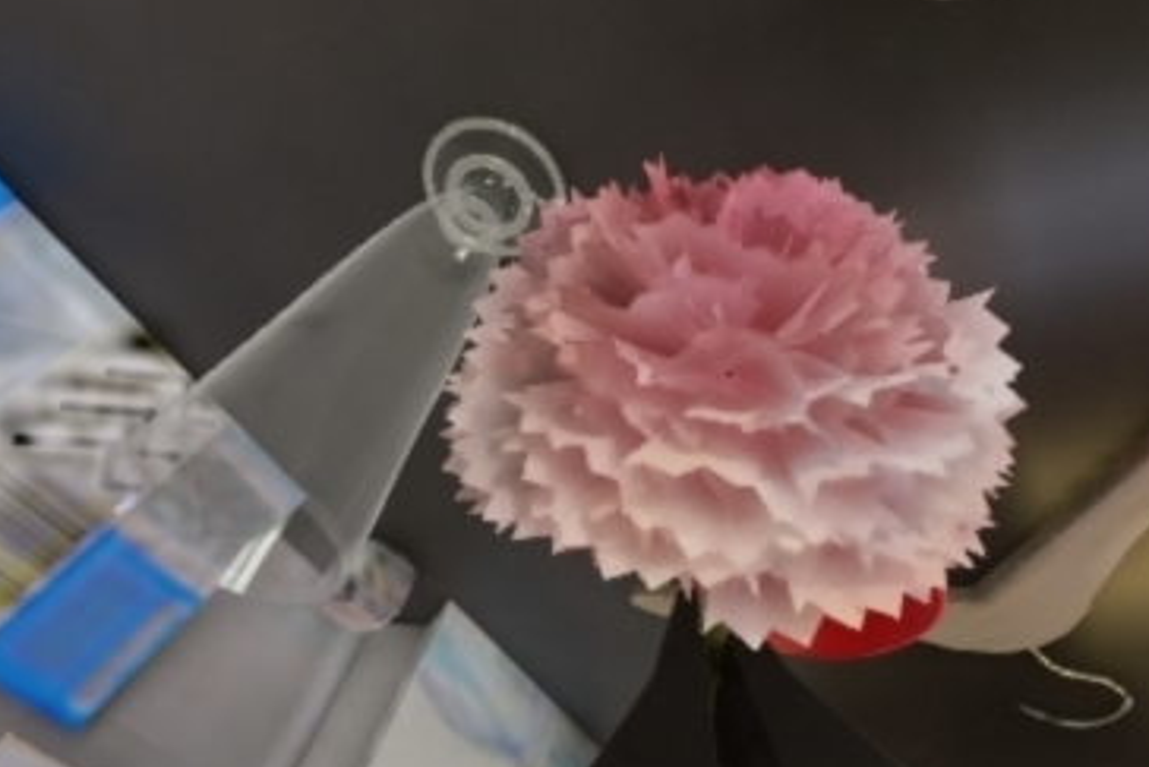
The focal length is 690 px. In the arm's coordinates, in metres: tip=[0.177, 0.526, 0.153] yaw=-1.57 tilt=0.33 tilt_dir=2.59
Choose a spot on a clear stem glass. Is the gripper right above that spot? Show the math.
Clear stem glass: at (345, 370)
Where the gripper would land: (747, 241)
Offset right in the image ≈ -0.078 m
Offset up in the image ≈ 0.029 m, ignoring height (the point only appears below the landing spot because of the viewpoint)
Image right, in the arm's axes = (cos(yaw), sin(yaw)) = (cos(-1.57), sin(-1.57)) = (0.001, -1.000)
Image up, in the arm's axes = (-sin(yaw), cos(yaw)) = (1.000, 0.001)
Move = offset right * image right + offset up * image up = -0.078 * (0.001, -1.000) + 0.029 * (1.000, 0.001) = (0.029, 0.078) m
Target = tip + move = (0.177, 0.526) + (0.029, 0.078) = (0.206, 0.604) m
Distance to move = sqrt(0.029^2 + 0.078^2) = 0.083 m
Lined up (within 0.02 m)? 0.083 >= 0.02, so no
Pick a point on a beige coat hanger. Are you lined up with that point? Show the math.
Beige coat hanger: at (1081, 547)
Where the gripper would land: (747, 241)
Offset right in the image ≈ 0.153 m
Offset up in the image ≈ -0.127 m
Image right, in the arm's axes = (cos(yaw), sin(yaw)) = (cos(-1.57), sin(-1.57)) = (0.001, -1.000)
Image up, in the arm's axes = (-sin(yaw), cos(yaw)) = (1.000, 0.001)
Move = offset right * image right + offset up * image up = 0.153 * (0.001, -1.000) + (-0.127) * (1.000, 0.001) = (-0.127, -0.153) m
Target = tip + move = (0.177, 0.526) + (-0.127, -0.153) = (0.050, 0.373) m
Distance to move = sqrt((-0.127)^2 + (-0.153)^2) = 0.199 m
Lined up (within 0.02 m)? 0.199 >= 0.02, so no
